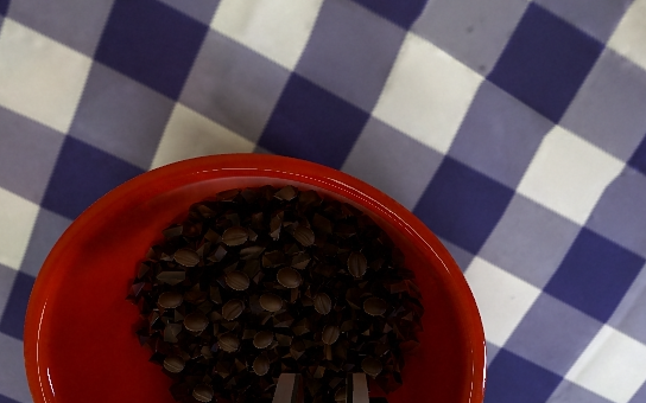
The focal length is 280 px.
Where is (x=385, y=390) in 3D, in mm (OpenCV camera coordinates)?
(33, 91, 143)

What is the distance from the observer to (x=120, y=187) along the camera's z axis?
9.2 cm

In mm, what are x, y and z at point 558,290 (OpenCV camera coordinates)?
(133, 49, 148)

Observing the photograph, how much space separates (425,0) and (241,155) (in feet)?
0.372

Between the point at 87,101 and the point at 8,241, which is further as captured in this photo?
the point at 8,241

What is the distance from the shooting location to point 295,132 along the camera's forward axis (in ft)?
0.454

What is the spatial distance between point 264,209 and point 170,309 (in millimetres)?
70

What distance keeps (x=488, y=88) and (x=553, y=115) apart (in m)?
0.036

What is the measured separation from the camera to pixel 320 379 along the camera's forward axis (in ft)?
0.499

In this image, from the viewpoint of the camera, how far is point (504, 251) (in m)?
0.145

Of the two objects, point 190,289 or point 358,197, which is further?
point 190,289

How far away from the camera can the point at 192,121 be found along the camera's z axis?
0.142 meters

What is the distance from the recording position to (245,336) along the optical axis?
137 millimetres

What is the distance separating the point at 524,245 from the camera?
14.3 centimetres

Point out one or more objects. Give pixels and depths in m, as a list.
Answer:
- red bowl (71, 384): 0.122 m

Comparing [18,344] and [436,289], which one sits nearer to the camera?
[436,289]

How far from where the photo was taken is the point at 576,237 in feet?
0.458

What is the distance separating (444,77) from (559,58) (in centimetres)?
5.6
